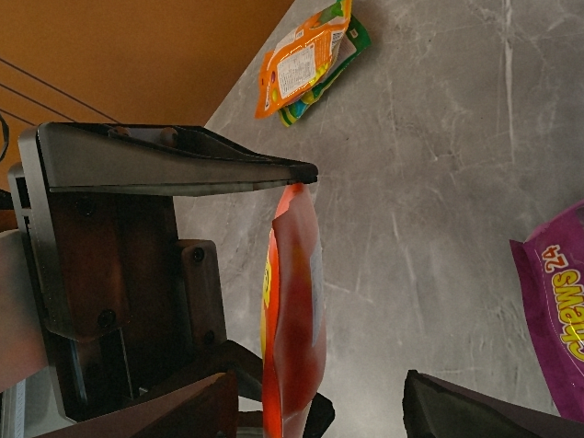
**Which has the lower depth value, the small red snack packet @ (x=288, y=334) or the orange snack bag @ (x=297, y=67)?**
The small red snack packet.

**Next: depth of the spot at (x=454, y=255) minus depth of the spot at (x=283, y=308). In centimeters, please. Round it.**
25 cm.

**depth from camera for the spot at (x=292, y=106)
In centimeters, please. Round it.**
52 cm.

**Estimate the camera's range to the spot at (x=285, y=53). In centimeters, please. Round it.**
50 cm.

